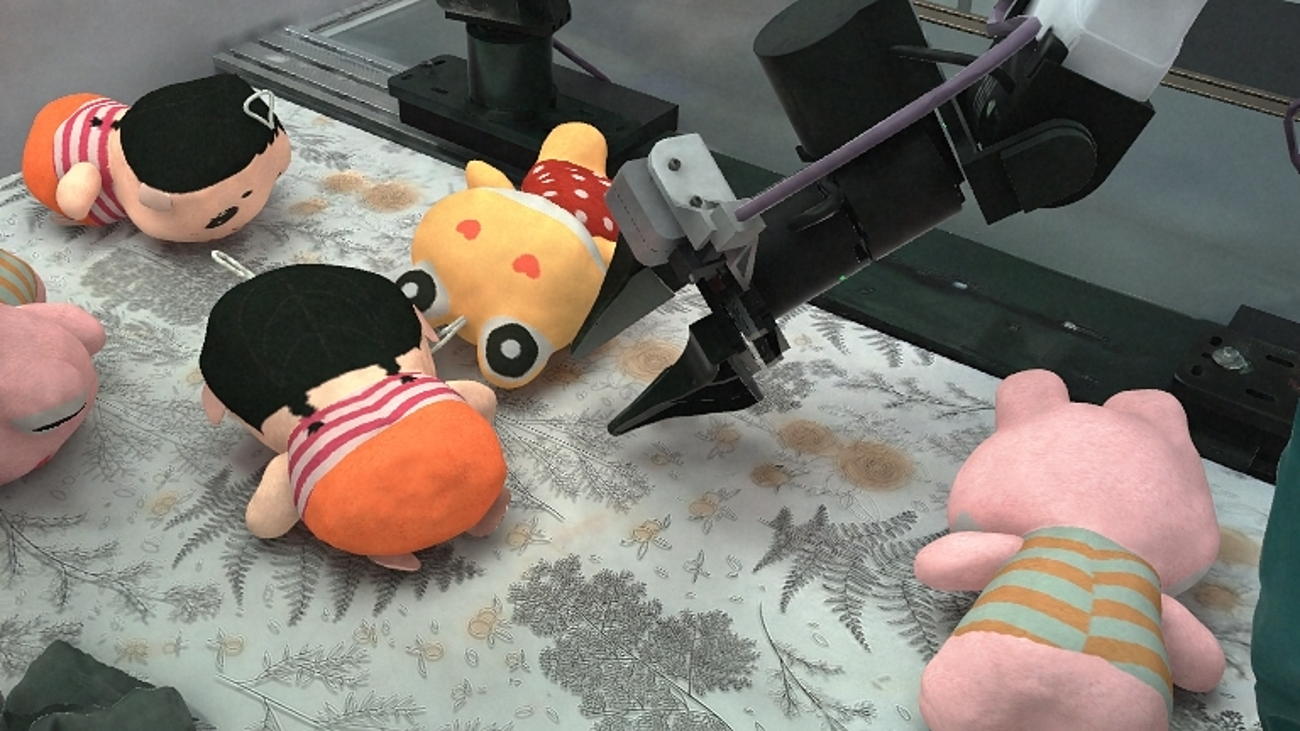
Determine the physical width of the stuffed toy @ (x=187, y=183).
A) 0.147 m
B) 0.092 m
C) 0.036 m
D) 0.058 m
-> B)
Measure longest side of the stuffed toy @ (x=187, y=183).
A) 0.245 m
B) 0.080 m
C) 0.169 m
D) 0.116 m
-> C)
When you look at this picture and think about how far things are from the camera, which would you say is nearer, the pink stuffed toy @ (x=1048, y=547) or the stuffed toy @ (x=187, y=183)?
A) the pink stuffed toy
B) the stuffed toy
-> A)
